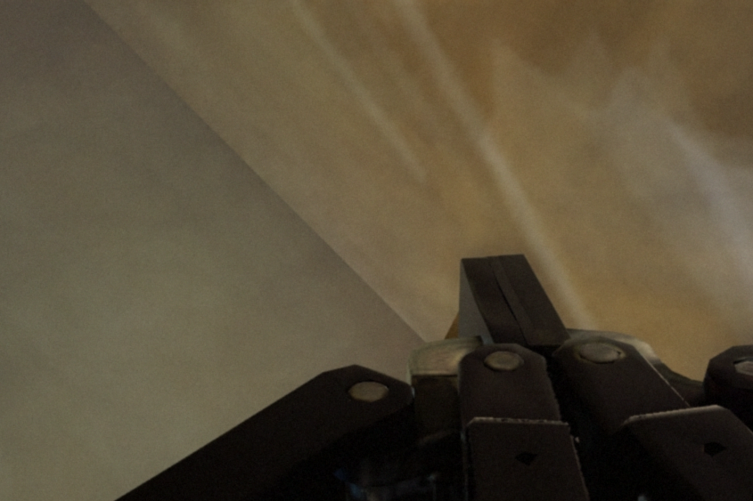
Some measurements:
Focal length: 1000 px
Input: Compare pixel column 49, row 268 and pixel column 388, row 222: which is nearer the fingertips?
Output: Pixel column 388, row 222
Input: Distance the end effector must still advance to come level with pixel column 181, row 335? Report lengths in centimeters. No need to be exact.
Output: 6 centimetres
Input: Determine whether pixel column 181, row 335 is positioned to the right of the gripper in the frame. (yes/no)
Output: No
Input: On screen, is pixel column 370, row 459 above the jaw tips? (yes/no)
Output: No
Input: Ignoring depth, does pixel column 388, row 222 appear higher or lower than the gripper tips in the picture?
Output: Higher
